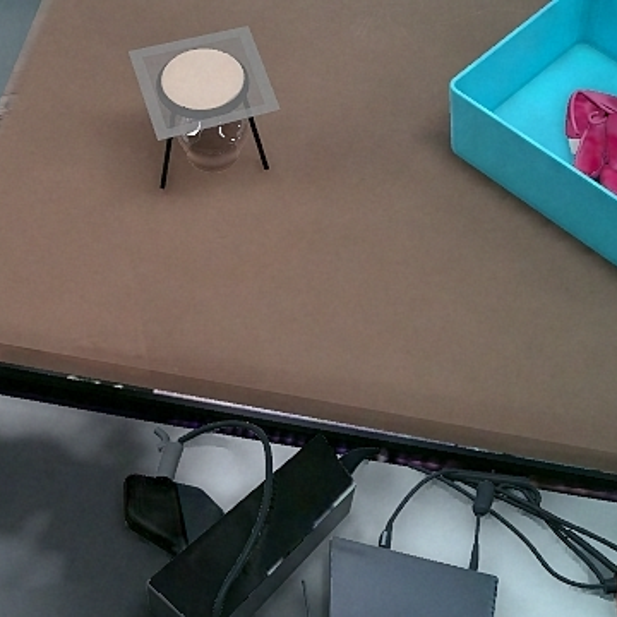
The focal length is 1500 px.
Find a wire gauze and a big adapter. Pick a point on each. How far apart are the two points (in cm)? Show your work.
Wire gauze: at (192, 65), depth ≈ 153.1 cm
Big adapter: at (324, 499), depth ≈ 133.7 cm
Gap in the image plane ≈ 43.0 cm
Depth gap = 153.1 - 133.7 = 19.4 cm
Distance = √(gap in the image plane² + depth gap²) = √(43.0² + 19.4²) = 47.2 cm
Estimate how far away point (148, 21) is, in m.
1.75
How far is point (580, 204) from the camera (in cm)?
147.5
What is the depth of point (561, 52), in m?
1.66
